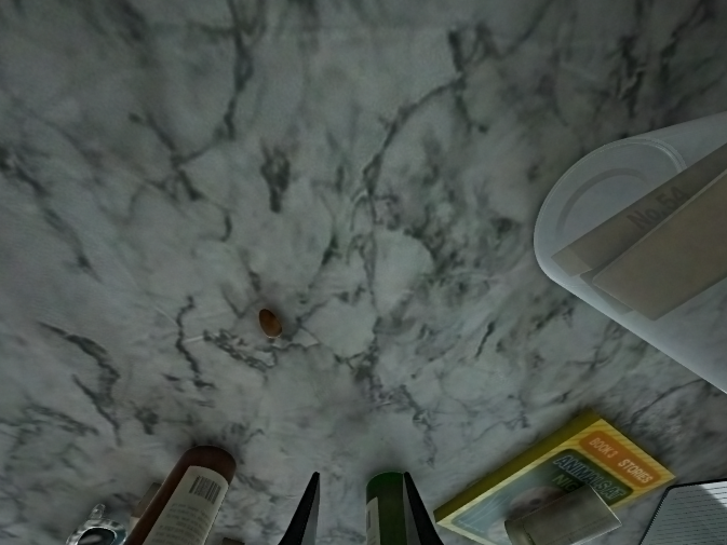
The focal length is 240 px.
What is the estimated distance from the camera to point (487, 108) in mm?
123

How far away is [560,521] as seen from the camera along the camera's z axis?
20.3 cm

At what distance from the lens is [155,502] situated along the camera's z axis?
0.165m

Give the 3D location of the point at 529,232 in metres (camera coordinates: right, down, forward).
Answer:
(0.100, -0.024, 0.145)

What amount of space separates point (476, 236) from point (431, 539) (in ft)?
0.455

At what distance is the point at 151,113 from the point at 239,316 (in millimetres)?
116

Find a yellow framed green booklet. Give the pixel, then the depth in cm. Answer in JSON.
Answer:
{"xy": [505, 490], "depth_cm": 21.7}

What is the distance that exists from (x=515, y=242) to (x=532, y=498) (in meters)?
0.257

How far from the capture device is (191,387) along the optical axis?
181 millimetres

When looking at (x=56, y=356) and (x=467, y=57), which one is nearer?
(x=467, y=57)

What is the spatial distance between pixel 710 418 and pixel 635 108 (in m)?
0.279

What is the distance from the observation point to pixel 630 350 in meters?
0.177

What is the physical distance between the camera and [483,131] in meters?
0.126

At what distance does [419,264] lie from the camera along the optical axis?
0.151 meters

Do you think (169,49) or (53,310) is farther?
(53,310)

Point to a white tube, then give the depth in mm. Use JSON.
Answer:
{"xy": [573, 521], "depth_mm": 199}

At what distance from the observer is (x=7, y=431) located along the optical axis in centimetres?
19.2

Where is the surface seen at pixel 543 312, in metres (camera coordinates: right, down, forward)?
(0.125, 0.028, 0.164)

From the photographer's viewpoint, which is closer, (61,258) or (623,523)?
(61,258)
